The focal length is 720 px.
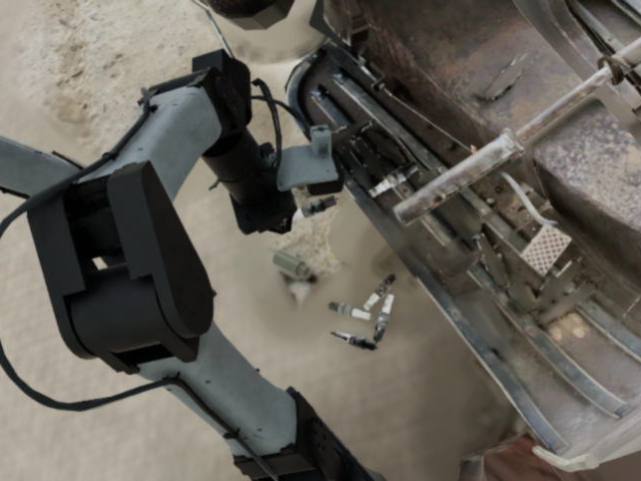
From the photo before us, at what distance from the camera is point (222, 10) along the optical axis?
0.94m

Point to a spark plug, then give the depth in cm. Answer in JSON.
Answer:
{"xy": [318, 208], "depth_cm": 89.5}

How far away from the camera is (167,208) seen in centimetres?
50.5

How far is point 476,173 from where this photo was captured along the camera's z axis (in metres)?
0.80

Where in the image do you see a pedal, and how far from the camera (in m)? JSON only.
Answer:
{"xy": [548, 238], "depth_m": 0.699}

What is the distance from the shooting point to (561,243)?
2.275ft

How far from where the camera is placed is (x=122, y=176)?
48.6 cm

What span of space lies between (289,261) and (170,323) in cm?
71.1

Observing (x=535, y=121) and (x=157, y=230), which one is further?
(x=535, y=121)

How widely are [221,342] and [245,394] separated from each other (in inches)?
2.16

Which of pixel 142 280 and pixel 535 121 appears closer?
pixel 142 280

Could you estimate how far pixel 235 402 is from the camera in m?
0.60

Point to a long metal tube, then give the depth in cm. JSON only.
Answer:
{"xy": [632, 59], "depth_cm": 78.9}

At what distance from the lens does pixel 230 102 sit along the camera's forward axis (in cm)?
69.4

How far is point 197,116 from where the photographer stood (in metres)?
0.64

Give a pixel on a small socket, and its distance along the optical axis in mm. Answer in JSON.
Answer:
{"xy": [291, 264], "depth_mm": 1194}

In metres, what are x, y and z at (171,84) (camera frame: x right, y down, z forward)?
(-0.140, -0.146, 0.685)

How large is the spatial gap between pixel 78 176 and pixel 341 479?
442mm

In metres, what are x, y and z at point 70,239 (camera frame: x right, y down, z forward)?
(-0.169, 0.000, 0.496)

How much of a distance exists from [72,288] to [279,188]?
0.35 metres

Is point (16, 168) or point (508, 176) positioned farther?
point (16, 168)
